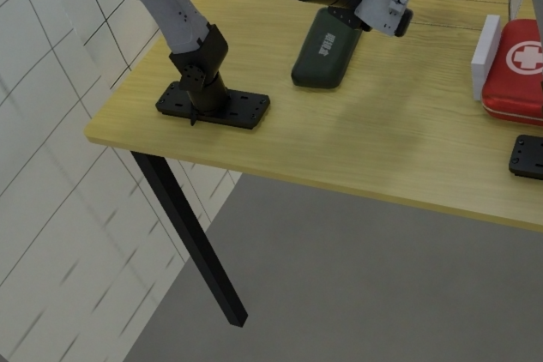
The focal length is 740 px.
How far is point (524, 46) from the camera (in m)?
1.187
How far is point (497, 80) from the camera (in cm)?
114.7
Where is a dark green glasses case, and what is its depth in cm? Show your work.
Position in the image: (323, 39)
Edges: (303, 42), (349, 62)
Size in pixels = sqrt((349 - 303)^2 + (62 - 42)^2) = 50 px
Physical size ≈ 9.0 cm
Depth = focal length * physical size / size in pixels = 740 * 9.0 / 50 = 133.2 cm
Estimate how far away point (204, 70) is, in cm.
116.2
